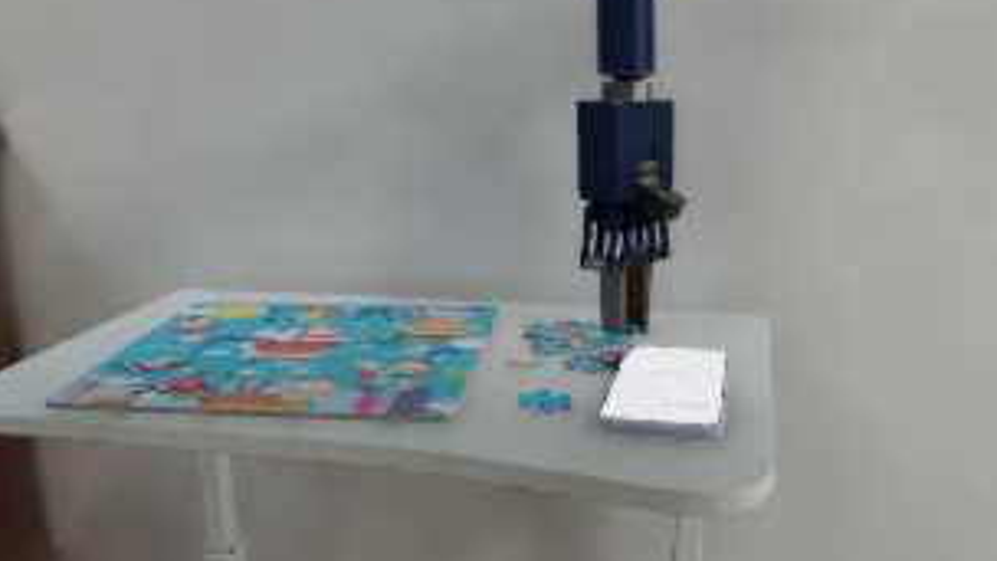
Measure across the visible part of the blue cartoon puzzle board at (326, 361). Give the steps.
Actual size ≈ 30.0 cm
Opposite edges: (108, 358), (475, 364)
Size in pixels = √((475 − 108)² + (364 − 358)²) = 367 px
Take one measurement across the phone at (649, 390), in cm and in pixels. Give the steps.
Actual size ≈ 8.0 cm
Opposite edges: (606, 387), (724, 396)
Size in pixels = √((724 − 606)² + (396 − 387)²) = 118 px
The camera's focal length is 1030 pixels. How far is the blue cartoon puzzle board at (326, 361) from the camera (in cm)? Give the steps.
Depth = focal length × actual size ÷ size in pixels = 1030 × 30.0 ÷ 367 = 84.2 cm
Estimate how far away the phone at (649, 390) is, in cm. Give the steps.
Depth = focal length × actual size ÷ size in pixels = 1030 × 8.0 ÷ 118 = 69.8 cm
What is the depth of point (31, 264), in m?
1.147
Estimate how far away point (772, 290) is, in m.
0.892
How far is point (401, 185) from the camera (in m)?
0.976
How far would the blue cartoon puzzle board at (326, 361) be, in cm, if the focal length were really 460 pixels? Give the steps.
Depth = focal length × actual size ÷ size in pixels = 460 × 30.0 ÷ 367 = 37.6 cm
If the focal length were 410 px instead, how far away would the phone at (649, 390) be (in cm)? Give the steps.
Depth = focal length × actual size ÷ size in pixels = 410 × 8.0 ÷ 118 = 27.8 cm
